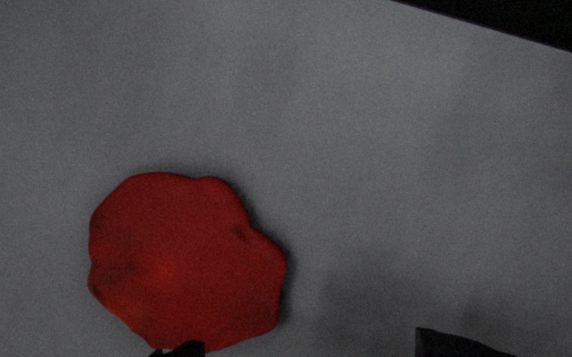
Tell me the distance from the camera to pixel (378, 293). Report lengths in cm.
From the lens, pixel (378, 293) is about 19.5 centimeters away.
distance from the red blob @ (155, 267) to pixel (263, 337), in cm?
The straight-line distance between the red blob @ (155, 267) and pixel (263, 337) is 5.2 centimeters.
Depth reading at the red blob @ (155, 267), in cm?
The range from the camera to the red blob @ (155, 267) is 20.0 centimeters.
Which is further into the scene, pixel (546, 156) or pixel (325, 244)?
Comparing how far pixel (546, 156) and pixel (325, 244) are from the camera, the farther is pixel (325, 244).
closer to camera: pixel (263, 337) or pixel (377, 117)?
Of pixel (263, 337) and pixel (377, 117), the camera is closer to pixel (377, 117).
how far pixel (567, 261) from pixel (378, 293)
Report lengths in cm.
The real-world distance between pixel (567, 261) and pixel (378, 293) is approximately 6.5 centimeters.
What's the depth to pixel (567, 261), in cm?
The depth of pixel (567, 261) is 17.6 centimeters.
